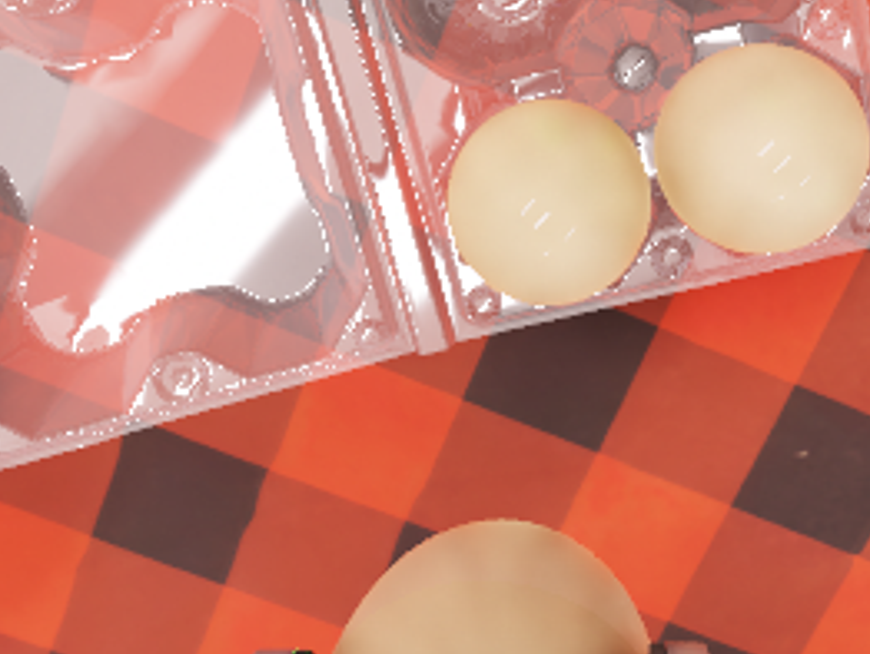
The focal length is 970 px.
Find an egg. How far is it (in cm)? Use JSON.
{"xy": [549, 217], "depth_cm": 18.2}
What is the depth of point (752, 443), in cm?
26.7
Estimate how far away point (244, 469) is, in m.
0.270
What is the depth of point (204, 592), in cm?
28.0
